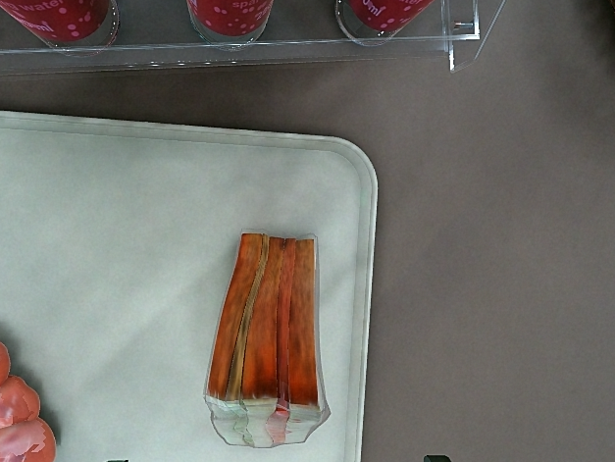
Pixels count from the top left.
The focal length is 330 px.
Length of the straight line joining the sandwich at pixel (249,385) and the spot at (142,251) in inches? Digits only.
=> 5.0
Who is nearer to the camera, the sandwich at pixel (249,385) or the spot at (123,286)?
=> sandwich at pixel (249,385)
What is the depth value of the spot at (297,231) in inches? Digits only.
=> 8.9
